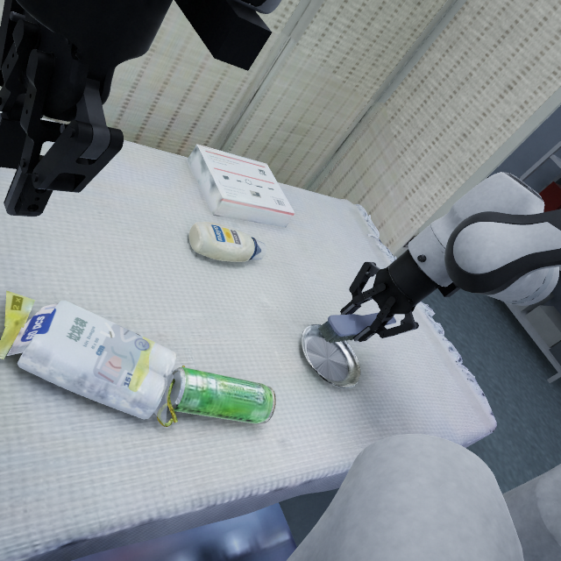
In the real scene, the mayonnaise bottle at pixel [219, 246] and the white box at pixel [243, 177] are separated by 25.8cm, point to point.
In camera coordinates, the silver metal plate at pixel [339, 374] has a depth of 93.4cm.
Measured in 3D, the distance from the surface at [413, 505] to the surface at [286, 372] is 59.5cm.
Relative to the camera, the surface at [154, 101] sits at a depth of 115.2cm.
